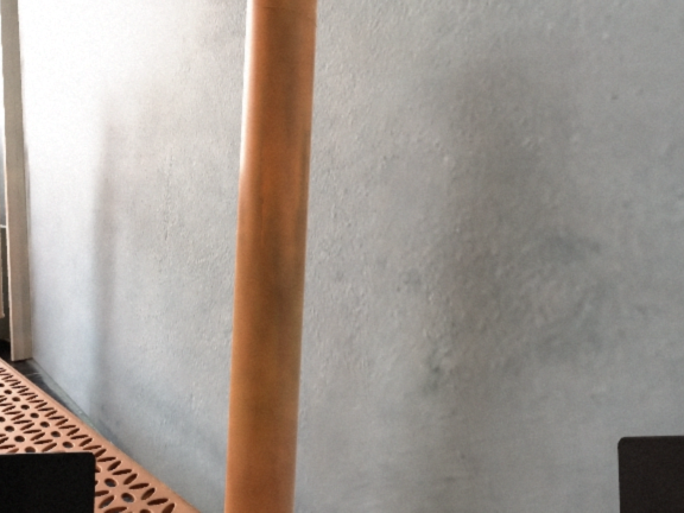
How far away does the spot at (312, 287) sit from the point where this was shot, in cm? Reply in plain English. From the viewpoint of this photo, the spot at (312, 287) is 32.2cm away.
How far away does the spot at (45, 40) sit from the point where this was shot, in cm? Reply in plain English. From the viewpoint of this photo, the spot at (45, 40) is 82.2cm away.
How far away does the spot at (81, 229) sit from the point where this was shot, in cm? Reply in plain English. From the viewpoint of this photo, the spot at (81, 229) is 70.0cm away.
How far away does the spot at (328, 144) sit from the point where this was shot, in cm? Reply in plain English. From the viewpoint of this photo, the spot at (328, 144) is 30.8cm away.
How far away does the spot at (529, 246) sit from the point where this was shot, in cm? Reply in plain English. From the viewpoint of this photo, the spot at (529, 246) is 21.1cm away.
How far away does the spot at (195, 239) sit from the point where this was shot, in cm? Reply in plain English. From the viewpoint of this photo, the spot at (195, 239) is 44.2cm away.
